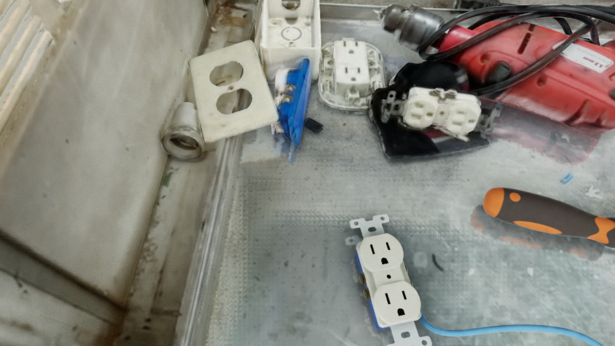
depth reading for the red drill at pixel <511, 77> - 15.6 inches.
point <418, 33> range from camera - 16.9 inches.
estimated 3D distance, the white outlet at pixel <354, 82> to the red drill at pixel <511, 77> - 5.8 inches.
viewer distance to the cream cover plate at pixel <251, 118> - 15.3 inches.
